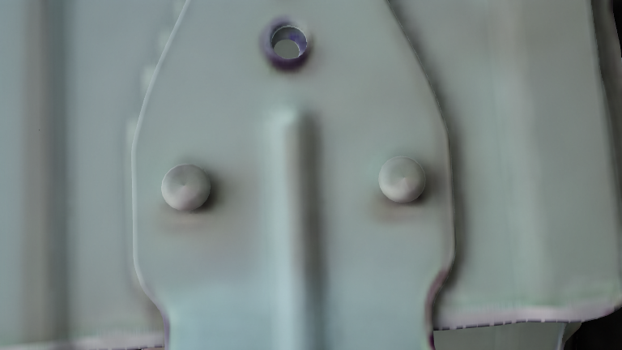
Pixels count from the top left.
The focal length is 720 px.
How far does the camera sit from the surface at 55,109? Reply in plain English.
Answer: Roughly 11.5 centimeters from the viewpoint.
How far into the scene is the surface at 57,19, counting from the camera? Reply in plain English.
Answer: 11.7 centimeters.
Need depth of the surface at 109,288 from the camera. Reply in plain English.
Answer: The depth is 11.3 centimeters.
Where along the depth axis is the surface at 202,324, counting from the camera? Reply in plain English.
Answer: The depth is 11.1 centimeters.
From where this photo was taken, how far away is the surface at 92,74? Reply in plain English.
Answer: That's 11.7 centimeters.
